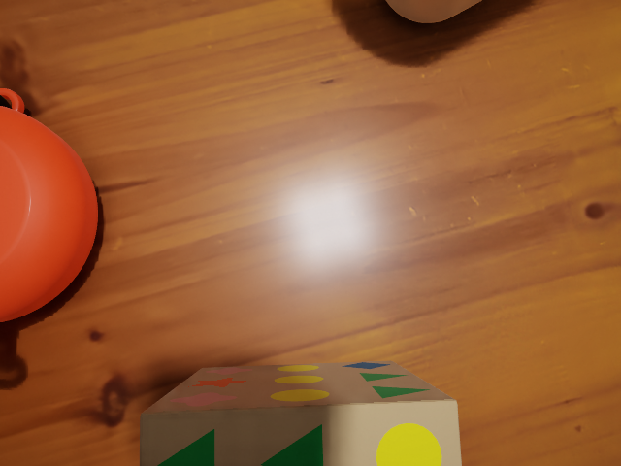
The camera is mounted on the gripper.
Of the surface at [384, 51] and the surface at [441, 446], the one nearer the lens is the surface at [441, 446].
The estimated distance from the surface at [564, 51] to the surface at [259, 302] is 179 mm.
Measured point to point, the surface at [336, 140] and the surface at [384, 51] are 47 mm apart.
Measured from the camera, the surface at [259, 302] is 196 mm away.
